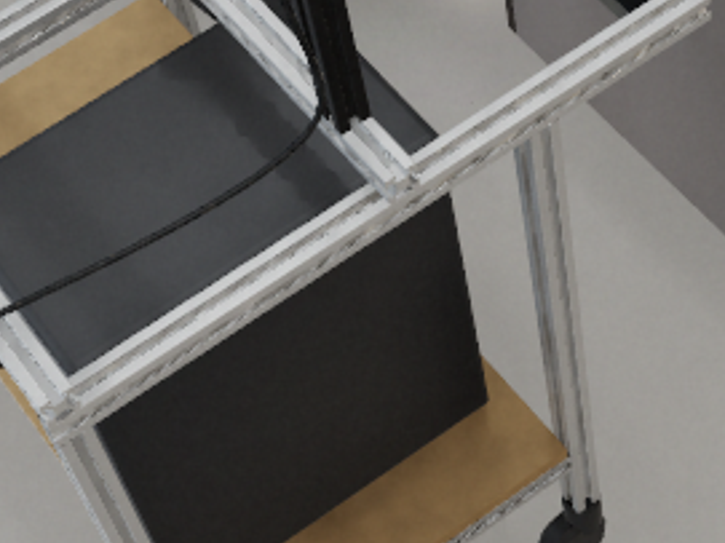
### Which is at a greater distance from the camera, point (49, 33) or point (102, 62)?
Point (102, 62) is further.

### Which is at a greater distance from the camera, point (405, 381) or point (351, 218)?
Point (405, 381) is further.

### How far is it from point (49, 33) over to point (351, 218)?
I get 0.24 m.

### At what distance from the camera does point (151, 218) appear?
1.22 m or so.

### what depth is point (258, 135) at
Roughly 1.24 m.

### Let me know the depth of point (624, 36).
I'd estimate 1.17 m.

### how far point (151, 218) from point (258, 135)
Best guess: 0.08 m.

